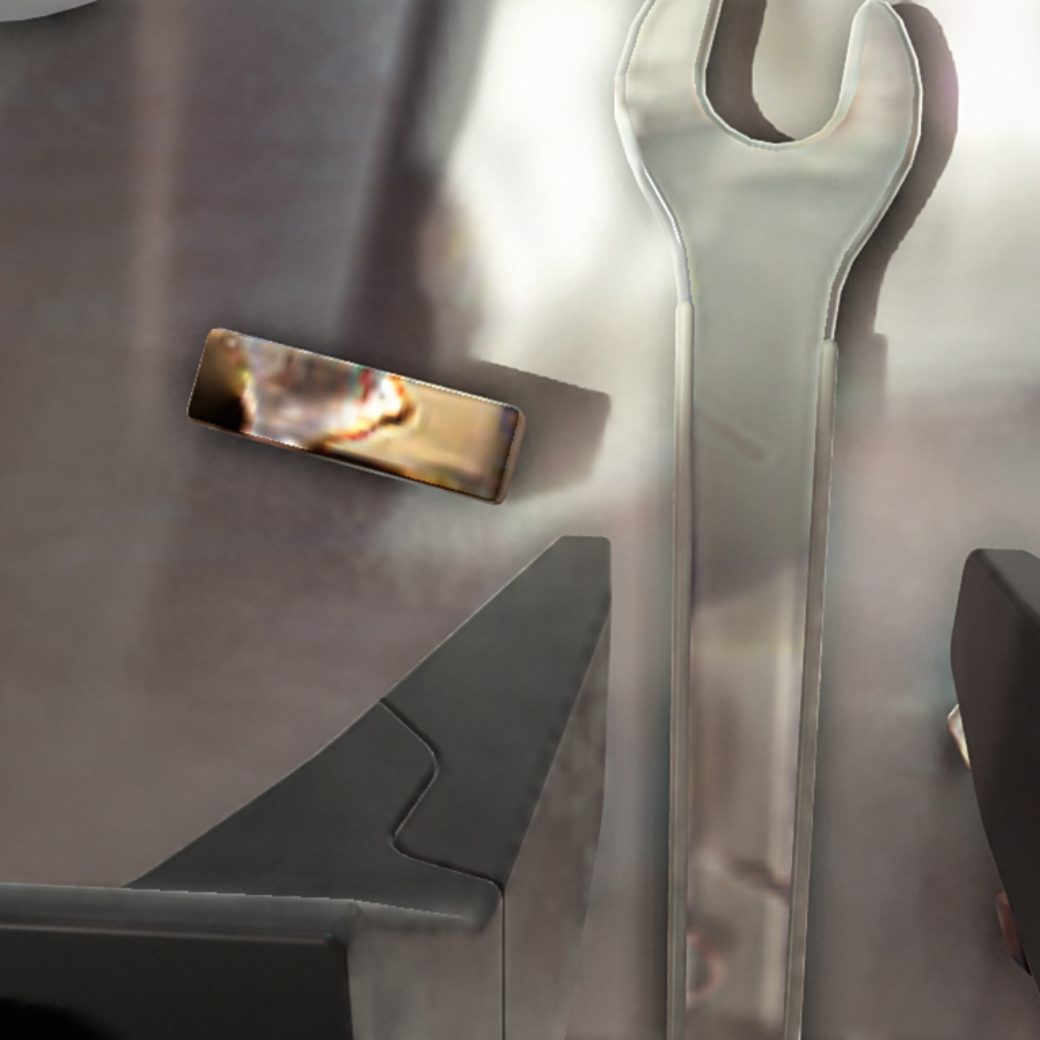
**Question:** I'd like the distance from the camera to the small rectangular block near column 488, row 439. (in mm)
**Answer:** 122 mm

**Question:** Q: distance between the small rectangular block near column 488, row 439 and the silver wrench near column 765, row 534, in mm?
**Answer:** 26 mm

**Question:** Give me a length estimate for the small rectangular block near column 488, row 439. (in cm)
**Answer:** 3.0 cm

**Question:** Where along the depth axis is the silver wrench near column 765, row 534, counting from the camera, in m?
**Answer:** 0.122 m

